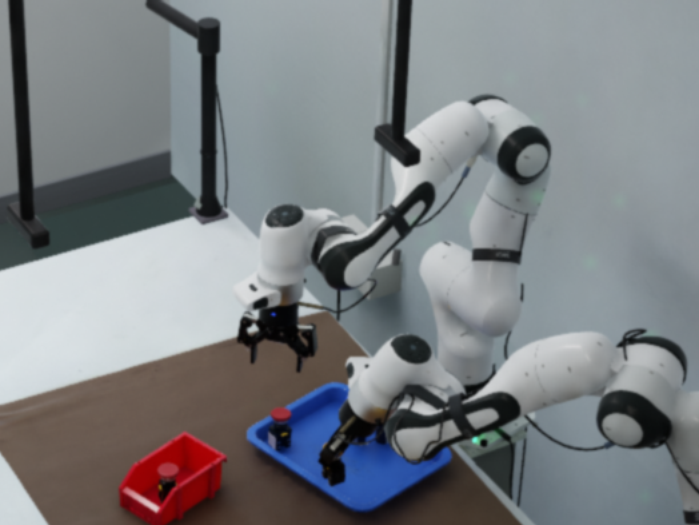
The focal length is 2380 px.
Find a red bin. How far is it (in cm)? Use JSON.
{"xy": [136, 486], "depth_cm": 446.6}
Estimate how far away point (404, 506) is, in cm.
446.2
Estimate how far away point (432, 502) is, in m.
4.47
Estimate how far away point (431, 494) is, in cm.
449.0
